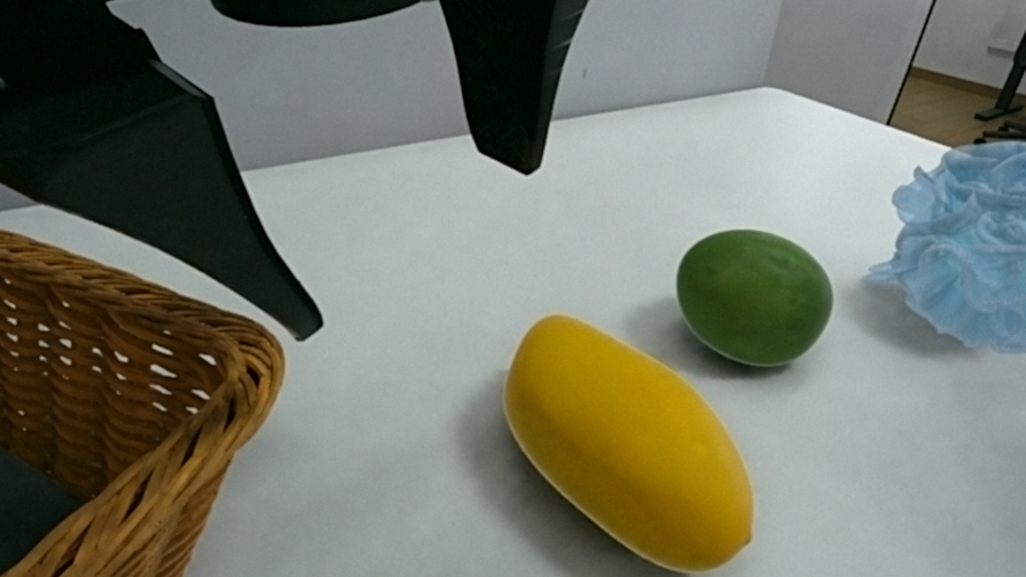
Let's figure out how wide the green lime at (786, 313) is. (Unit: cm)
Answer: Around 8.0cm.
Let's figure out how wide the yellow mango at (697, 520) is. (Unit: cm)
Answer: Around 5.9cm.
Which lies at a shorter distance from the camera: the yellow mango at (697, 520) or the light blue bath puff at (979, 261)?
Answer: The yellow mango.
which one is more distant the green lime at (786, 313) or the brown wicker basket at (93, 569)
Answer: The green lime.
